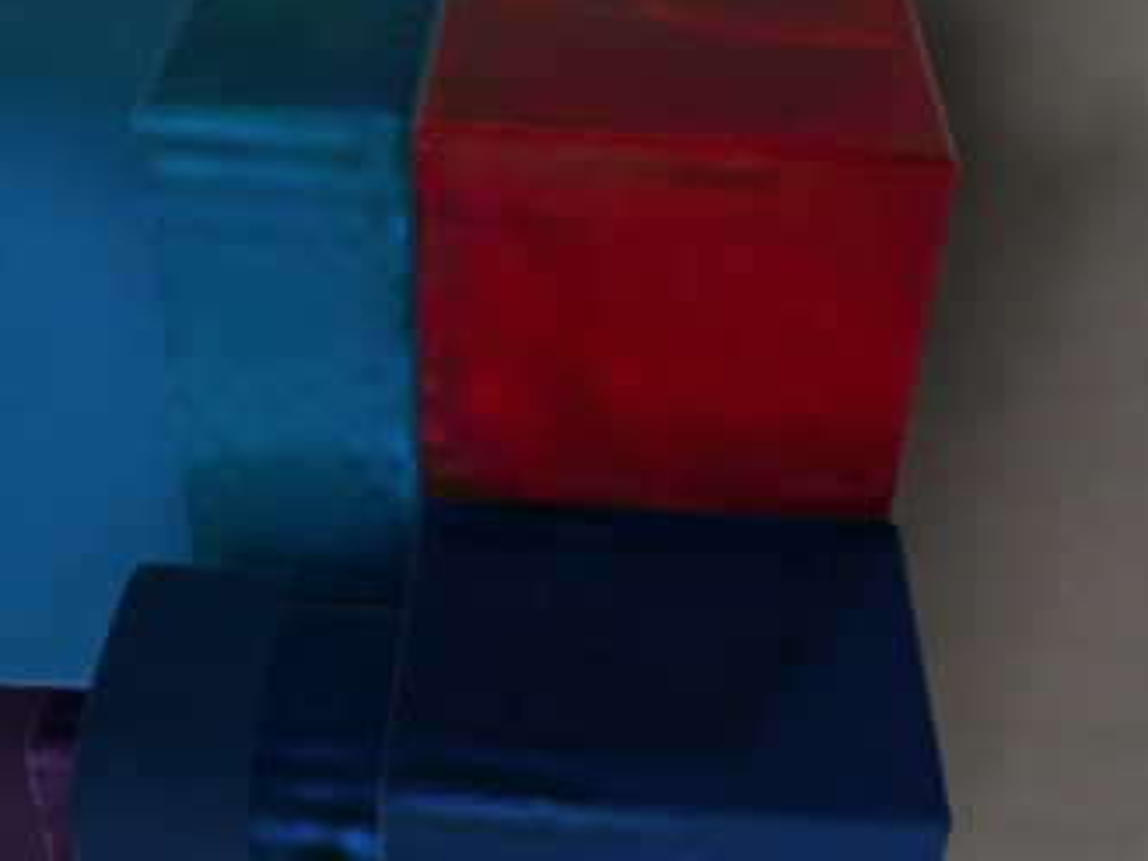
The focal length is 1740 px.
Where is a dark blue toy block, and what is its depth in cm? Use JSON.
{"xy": [526, 827], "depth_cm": 11.4}
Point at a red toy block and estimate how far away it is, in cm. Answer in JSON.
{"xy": [593, 169], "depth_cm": 11.8}
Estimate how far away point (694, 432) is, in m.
0.132
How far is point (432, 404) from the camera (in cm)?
13.1
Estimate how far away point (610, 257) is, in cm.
12.2
